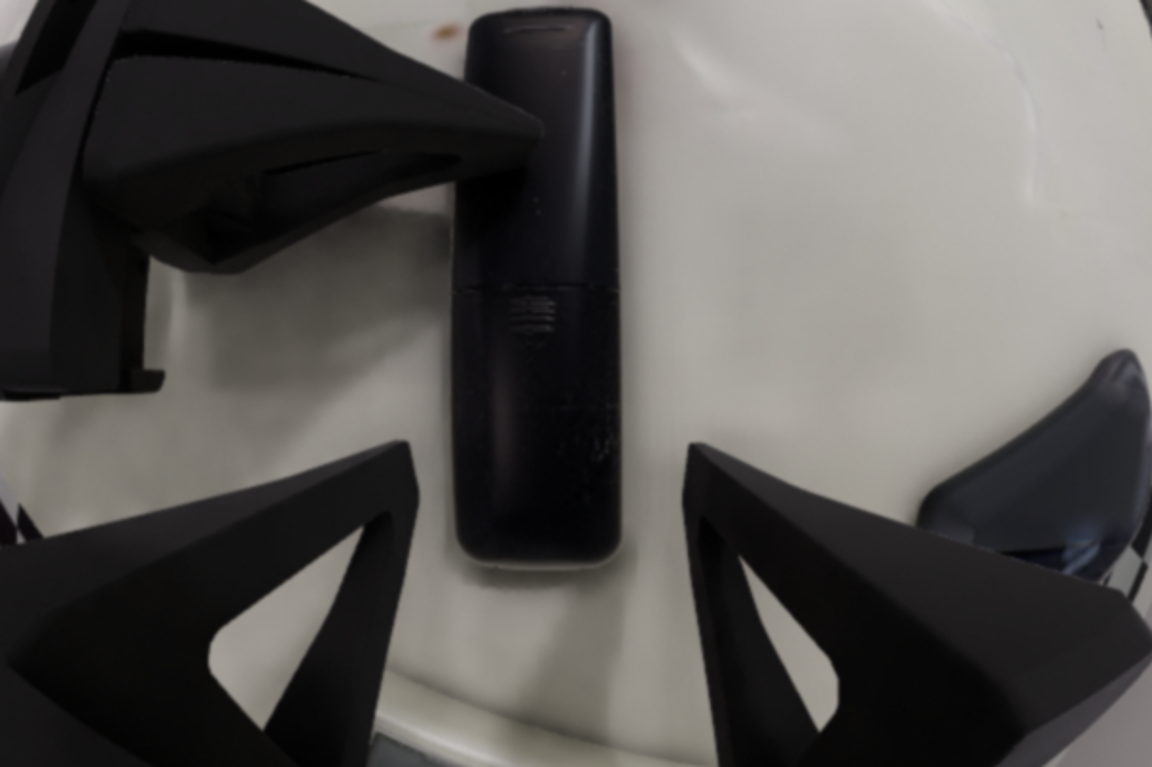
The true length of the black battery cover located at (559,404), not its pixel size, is 0.06m.
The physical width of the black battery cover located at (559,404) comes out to 0.04m.
